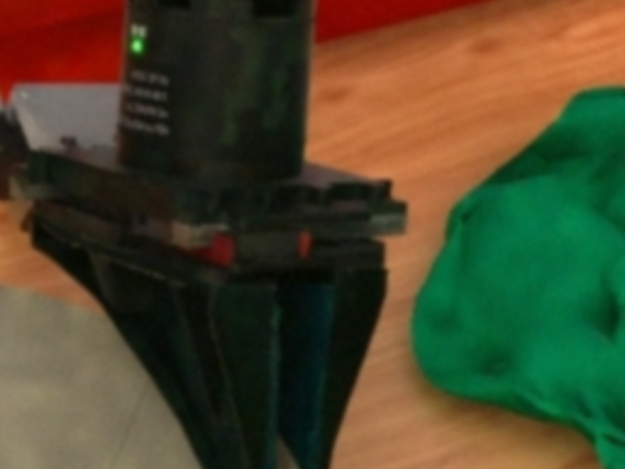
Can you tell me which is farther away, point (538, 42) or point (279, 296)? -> point (538, 42)
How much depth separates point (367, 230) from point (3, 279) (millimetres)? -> 168
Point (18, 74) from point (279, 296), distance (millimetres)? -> 245
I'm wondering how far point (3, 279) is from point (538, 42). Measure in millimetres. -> 247
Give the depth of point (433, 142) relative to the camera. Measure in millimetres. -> 1100
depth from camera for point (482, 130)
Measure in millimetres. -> 1107
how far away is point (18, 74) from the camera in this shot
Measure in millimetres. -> 1076
